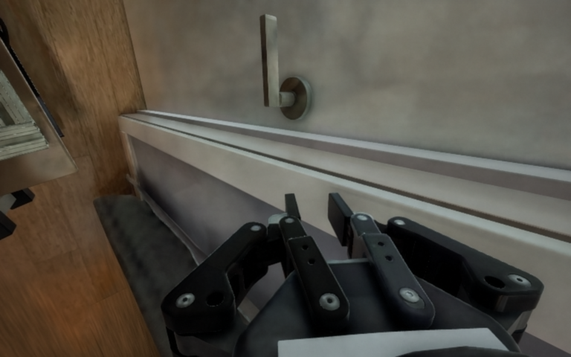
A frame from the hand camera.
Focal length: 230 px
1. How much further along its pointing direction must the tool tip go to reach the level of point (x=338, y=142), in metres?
Point (x=338, y=142) is 0.141 metres ahead.
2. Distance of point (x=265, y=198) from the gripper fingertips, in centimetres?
approx 14.5 centimetres
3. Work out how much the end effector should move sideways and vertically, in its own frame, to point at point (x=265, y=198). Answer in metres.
Aligning the claw with point (x=265, y=198) in the gripper's own frame takes 0.037 metres to the left and 0.050 metres down.
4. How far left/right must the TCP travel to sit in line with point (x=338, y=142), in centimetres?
6.2 centimetres to the right to line up with point (x=338, y=142).
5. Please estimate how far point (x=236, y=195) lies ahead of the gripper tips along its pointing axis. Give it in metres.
Roughly 0.237 metres ahead of the tips.
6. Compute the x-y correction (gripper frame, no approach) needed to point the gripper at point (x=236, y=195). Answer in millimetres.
In the end effector's frame, pointing the fingers straight at point (x=236, y=195) calls for a shift of 92 millimetres to the left and 91 millimetres down.
